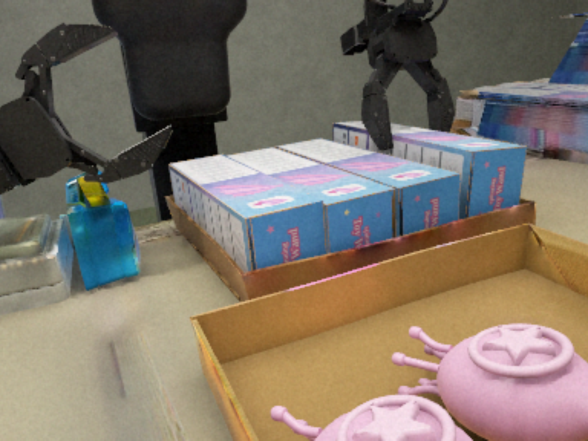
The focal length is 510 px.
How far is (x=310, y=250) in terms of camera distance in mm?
523

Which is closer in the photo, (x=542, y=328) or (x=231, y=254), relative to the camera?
(x=542, y=328)

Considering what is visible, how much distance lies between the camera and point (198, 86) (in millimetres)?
906

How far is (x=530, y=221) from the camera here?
62.0cm

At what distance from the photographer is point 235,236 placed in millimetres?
524

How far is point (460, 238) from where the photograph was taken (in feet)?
1.910

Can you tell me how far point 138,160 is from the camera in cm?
55.3

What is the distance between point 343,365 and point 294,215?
156mm

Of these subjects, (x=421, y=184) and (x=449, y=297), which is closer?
(x=449, y=297)

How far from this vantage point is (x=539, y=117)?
100.4 centimetres

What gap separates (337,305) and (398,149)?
303 mm

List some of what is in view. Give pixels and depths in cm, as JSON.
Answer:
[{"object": "toy wand box", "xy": [434, 192], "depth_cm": 56.4}, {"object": "digital scale", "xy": [29, 248], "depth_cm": 56.2}, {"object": "blue tape dispenser", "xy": [95, 245], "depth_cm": 59.1}, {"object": "pink plastic wand", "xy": [519, 405], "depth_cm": 29.2}]

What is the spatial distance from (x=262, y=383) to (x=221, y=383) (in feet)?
0.251

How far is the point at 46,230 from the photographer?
0.624m

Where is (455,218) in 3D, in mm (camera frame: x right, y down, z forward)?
(186, -3, 589)

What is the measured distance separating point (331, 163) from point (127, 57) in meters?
0.441

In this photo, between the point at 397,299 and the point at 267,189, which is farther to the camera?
the point at 267,189

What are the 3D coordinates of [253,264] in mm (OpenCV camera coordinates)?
(-40, 43, 504)
